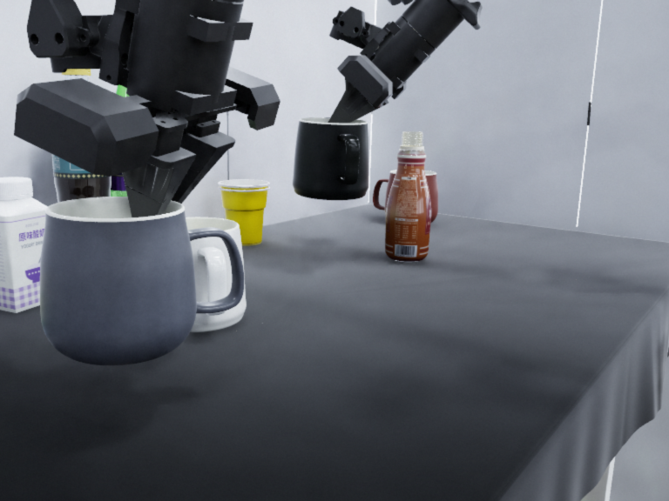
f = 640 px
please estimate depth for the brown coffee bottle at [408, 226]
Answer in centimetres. 82
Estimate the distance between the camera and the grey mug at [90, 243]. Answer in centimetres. 34
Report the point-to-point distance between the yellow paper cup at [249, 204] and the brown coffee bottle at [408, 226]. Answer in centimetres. 23
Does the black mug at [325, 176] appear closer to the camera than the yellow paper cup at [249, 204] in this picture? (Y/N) Y
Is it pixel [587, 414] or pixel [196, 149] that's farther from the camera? pixel [587, 414]
